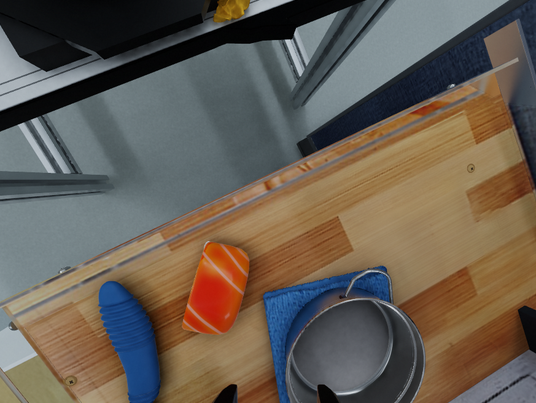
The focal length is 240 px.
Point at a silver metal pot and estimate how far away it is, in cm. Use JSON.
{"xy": [361, 346], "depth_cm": 19.7}
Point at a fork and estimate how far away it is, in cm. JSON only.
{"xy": [140, 377], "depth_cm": 16.1}
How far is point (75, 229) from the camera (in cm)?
64.6
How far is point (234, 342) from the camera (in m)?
0.186
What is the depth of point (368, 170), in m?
0.190
